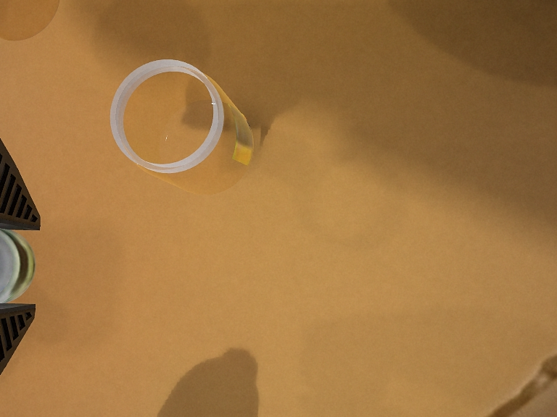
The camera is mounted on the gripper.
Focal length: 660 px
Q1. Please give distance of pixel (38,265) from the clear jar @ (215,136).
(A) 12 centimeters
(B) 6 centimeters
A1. (A)

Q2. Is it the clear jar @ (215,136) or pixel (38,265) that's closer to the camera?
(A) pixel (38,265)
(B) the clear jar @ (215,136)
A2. (B)

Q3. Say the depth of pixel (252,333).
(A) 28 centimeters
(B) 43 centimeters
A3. (A)

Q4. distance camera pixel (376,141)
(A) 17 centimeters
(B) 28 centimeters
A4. (B)

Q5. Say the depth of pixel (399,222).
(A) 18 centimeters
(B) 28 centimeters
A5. (B)

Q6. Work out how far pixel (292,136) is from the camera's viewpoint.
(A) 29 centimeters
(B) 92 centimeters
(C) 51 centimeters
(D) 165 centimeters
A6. (A)

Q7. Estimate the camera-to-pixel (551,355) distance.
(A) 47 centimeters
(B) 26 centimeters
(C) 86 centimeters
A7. (B)

